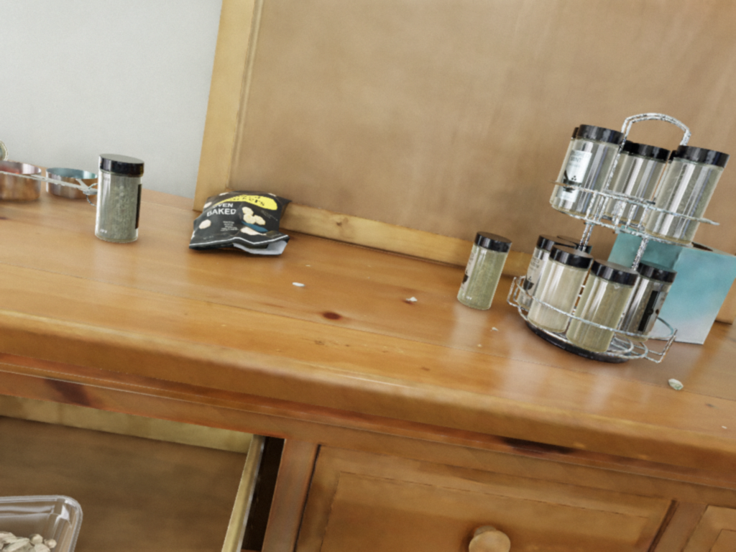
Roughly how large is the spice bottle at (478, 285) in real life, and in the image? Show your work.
Actual size ≈ 7.6 cm
Opposite edges: (472, 307), (490, 249)
Size in pixels = √((490 - 472)² + (307 - 249)²) = 61 px
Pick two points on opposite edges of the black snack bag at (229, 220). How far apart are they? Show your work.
Actual size ≈ 10.9 cm
Opposite edges: (195, 218), (279, 224)
Size in pixels = √((279 - 195)² + (224 - 218)²) = 84 px
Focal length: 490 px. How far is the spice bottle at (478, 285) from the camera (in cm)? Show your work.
Depth = focal length × actual size / size in pixels = 490 × 7.6 / 61 = 61.0 cm
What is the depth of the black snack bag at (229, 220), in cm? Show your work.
Depth = focal length × actual size / size in pixels = 490 × 10.9 / 84 = 63.6 cm
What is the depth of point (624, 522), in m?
0.52
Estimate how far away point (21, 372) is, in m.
0.42
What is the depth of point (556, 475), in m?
0.50
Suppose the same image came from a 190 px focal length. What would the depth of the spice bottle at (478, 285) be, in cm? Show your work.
Depth = focal length × actual size / size in pixels = 190 × 7.6 / 61 = 23.7 cm
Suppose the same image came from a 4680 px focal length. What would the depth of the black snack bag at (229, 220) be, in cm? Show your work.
Depth = focal length × actual size / size in pixels = 4680 × 10.9 / 84 = 607.3 cm
